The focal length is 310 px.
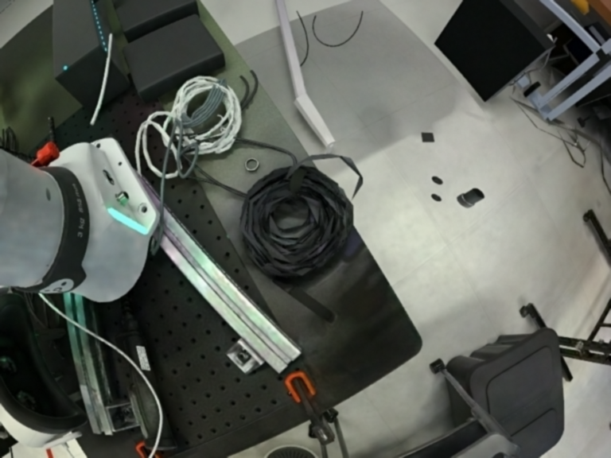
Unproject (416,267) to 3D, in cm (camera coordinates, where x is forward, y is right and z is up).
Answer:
(116.4, 43.6, -15.2)

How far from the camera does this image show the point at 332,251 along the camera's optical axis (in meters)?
0.385

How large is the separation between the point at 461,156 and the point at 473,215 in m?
0.273

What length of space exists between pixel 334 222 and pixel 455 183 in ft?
3.457

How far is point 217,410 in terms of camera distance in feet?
1.209

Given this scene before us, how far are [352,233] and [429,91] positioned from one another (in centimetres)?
122.6

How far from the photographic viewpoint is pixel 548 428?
0.771 m

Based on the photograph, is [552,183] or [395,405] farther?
[552,183]

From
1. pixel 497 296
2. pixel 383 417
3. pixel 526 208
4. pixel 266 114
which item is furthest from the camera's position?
pixel 526 208

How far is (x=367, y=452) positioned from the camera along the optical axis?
102.5cm

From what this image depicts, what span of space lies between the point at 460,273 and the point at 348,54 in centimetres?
112.5

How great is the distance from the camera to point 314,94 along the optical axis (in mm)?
1285

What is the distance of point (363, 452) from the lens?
40.34 inches

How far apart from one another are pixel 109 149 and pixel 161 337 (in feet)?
0.881

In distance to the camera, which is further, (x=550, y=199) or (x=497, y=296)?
(x=550, y=199)

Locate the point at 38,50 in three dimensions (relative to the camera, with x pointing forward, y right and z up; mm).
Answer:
(499, -694, 464)

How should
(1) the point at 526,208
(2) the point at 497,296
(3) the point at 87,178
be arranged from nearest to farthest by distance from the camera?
(3) the point at 87,178, (2) the point at 497,296, (1) the point at 526,208

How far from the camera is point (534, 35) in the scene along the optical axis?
2.724 ft

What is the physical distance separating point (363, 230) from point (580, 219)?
127.0cm

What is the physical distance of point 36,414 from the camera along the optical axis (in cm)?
21.2

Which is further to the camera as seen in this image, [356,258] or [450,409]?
[450,409]

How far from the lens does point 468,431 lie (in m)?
0.643

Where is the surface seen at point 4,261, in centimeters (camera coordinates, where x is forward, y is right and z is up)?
(14.8, -21.7, -2.4)
